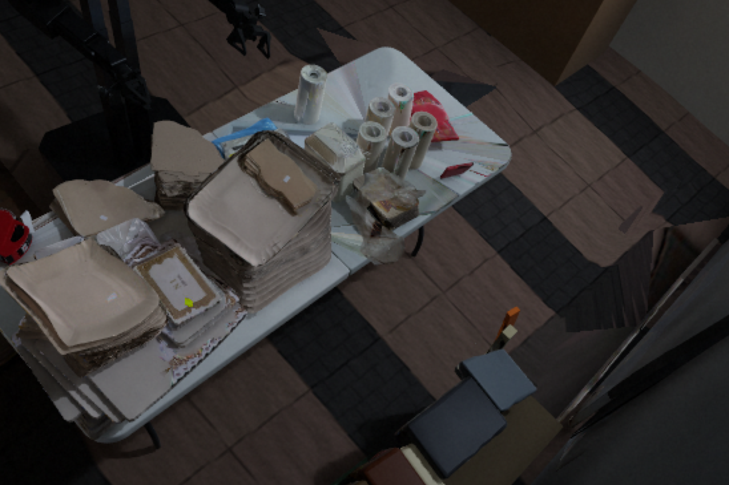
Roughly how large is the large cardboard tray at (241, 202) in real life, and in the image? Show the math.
Real span ≈ 34.6 cm
Opposite edges: (220, 240), (303, 158)
Span in pixels = sqrt((303 - 220)^2 + (240 - 158)^2) = 117 px
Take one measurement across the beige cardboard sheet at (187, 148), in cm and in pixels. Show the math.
Real span ≈ 21.0 cm
Opposite edges: (151, 144), (217, 153)
Span in pixels = sqrt((217 - 151)^2 + (153 - 144)^2) = 67 px
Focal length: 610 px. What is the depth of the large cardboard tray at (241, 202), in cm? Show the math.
Depth = focal length * real span / span in pixels = 610 * 34.6 / 117 = 180.4 cm
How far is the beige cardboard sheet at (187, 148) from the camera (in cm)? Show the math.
Depth = focal length * real span / span in pixels = 610 * 21.0 / 67 = 191.2 cm
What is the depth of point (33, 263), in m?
1.40
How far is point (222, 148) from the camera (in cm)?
202.4
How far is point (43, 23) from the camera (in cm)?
189.4
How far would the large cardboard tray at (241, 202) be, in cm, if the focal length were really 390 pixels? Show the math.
Depth = focal length * real span / span in pixels = 390 * 34.6 / 117 = 115.3 cm
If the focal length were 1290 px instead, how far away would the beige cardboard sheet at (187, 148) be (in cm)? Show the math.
Depth = focal length * real span / span in pixels = 1290 * 21.0 / 67 = 404.3 cm
